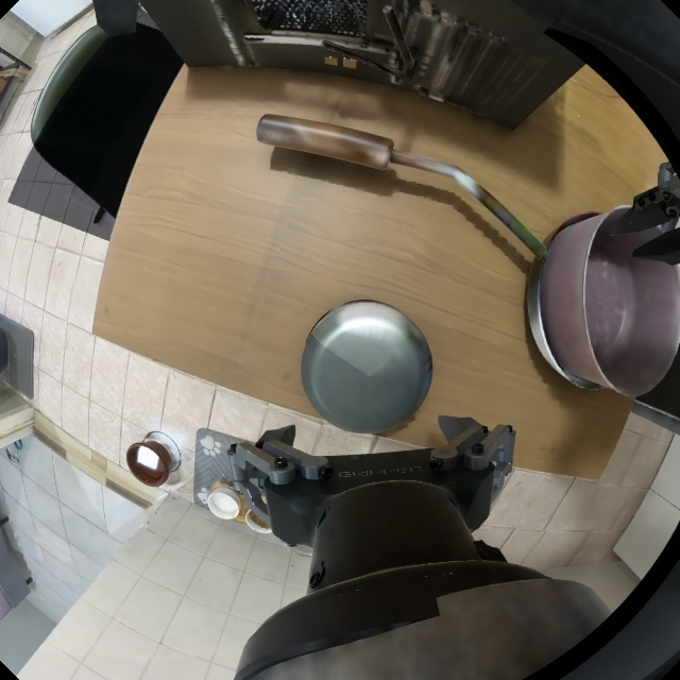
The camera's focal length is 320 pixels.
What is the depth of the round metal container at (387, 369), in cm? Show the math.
True span ≈ 11.4 cm
Opposite edges: (367, 299), (367, 433)
Apparent span = 433 − 299 = 134 px
Distance from the camera = focal length × true span / apparent span = 320 × 11.4 / 134 = 27.2 cm
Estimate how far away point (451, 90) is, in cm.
25.5
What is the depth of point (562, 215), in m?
0.294
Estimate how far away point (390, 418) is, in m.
0.264
